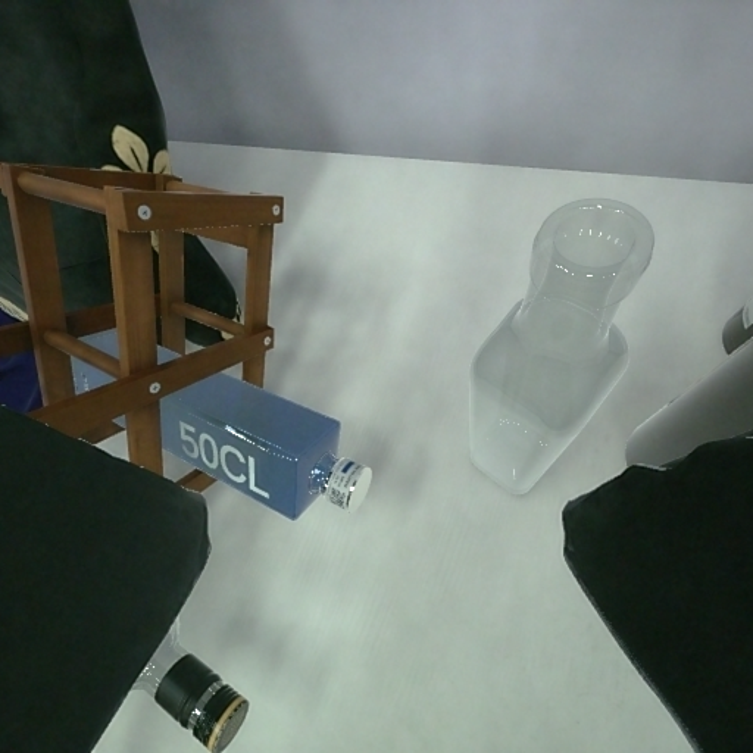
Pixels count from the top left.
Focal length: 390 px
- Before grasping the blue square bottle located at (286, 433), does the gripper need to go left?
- yes
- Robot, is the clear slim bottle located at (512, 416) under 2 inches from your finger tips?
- no
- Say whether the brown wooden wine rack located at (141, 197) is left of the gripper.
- yes
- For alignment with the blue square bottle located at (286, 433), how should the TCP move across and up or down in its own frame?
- To center the blue square bottle located at (286, 433) on the tool axis, the gripper moves 2.6 inches left and 2.7 inches down.
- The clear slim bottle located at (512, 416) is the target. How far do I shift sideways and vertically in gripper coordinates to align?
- It's 2.3 inches right and 0.9 inches down in the gripper's frame.
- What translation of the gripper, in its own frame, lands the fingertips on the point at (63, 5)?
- The fingertips will meet the point at (63, 5) after a gripper-frame move of 9.4 inches left, 9.4 inches up and 11.4 inches forward.
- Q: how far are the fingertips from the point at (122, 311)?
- approx 8.6 inches
